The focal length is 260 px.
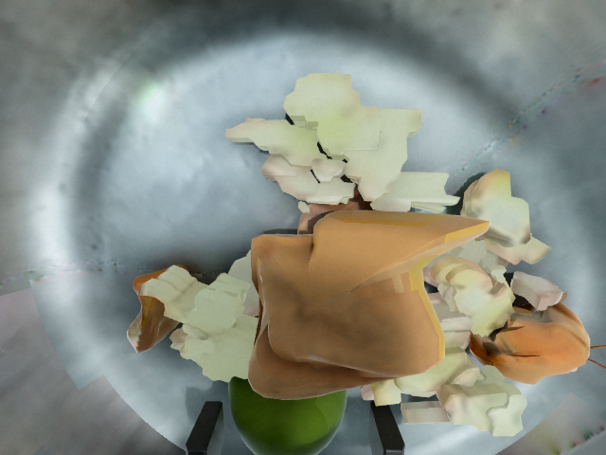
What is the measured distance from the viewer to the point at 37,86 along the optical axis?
77 millimetres

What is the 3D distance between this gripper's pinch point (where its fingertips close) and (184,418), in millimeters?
61

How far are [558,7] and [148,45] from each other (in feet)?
0.392

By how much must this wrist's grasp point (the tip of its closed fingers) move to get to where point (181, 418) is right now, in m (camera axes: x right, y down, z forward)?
(-0.057, 0.014, 0.020)

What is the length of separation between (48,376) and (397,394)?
138mm

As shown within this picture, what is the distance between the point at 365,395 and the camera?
10.4 centimetres

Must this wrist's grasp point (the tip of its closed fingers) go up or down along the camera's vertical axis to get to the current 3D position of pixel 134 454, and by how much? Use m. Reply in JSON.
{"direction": "down", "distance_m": 0.023}

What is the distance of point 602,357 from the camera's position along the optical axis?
100 millimetres

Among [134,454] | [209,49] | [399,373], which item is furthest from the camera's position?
[134,454]

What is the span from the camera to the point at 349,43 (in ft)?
0.271

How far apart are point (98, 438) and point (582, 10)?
22.6 centimetres

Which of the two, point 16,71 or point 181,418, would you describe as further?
point 181,418

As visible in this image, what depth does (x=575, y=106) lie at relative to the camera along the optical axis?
0.266ft

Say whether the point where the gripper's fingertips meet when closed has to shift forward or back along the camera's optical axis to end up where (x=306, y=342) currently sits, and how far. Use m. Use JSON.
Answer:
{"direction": "back", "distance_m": 0.049}

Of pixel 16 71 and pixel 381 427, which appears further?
pixel 381 427

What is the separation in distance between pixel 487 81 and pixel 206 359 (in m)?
0.138

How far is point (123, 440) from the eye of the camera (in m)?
0.117

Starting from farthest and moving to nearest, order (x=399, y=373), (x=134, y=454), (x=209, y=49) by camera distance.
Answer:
1. (x=134, y=454)
2. (x=209, y=49)
3. (x=399, y=373)

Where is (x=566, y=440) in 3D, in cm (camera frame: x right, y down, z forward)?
(10.8, 8.7, 10.5)

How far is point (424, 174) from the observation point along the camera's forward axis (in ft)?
0.236

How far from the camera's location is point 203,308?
8.5 centimetres

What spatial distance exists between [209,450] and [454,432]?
0.110 metres

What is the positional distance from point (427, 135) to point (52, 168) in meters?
0.132

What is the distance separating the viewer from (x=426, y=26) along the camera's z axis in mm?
79

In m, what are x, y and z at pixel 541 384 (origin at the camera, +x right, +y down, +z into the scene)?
(0.102, 0.067, 0.110)

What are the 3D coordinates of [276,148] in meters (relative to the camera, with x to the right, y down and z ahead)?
(-0.009, -0.025, 0.082)

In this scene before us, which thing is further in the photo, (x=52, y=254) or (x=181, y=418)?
(x=181, y=418)
